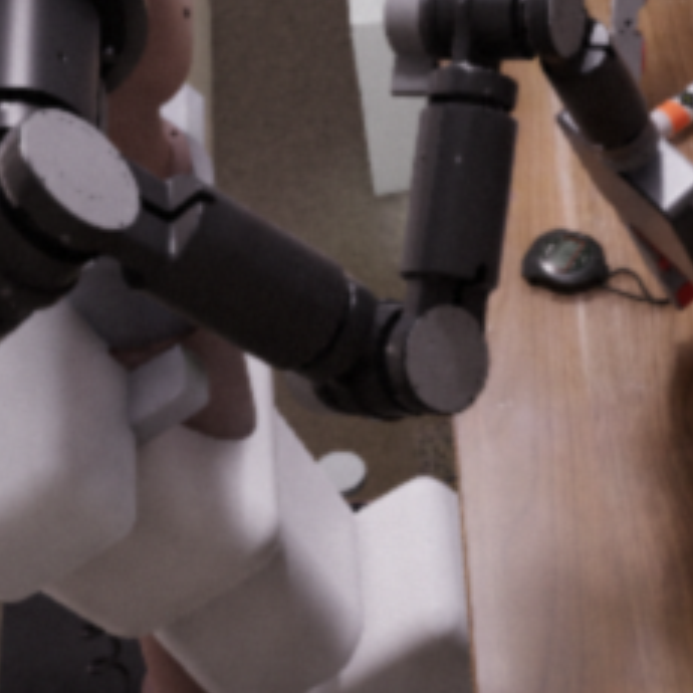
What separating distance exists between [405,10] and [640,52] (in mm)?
544

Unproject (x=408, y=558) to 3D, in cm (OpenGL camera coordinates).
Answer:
(5.9, -20.4, -246.9)

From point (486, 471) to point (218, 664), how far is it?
1.791 feet

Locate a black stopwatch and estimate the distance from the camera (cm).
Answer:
(564,275), 210.0 cm

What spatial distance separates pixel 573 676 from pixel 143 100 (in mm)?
525

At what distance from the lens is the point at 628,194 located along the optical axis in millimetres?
1811

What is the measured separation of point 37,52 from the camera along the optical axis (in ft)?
5.436

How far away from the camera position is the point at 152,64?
187.2 centimetres

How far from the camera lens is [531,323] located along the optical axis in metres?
2.092

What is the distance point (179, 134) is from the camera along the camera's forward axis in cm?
211.1

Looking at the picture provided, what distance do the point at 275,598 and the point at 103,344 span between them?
1.152 feet

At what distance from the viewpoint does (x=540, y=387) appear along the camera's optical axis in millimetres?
2043

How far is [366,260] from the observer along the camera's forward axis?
341.1 centimetres

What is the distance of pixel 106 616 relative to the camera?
90.10 inches

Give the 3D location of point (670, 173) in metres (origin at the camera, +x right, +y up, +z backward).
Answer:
(0.223, 0.119, -1.767)
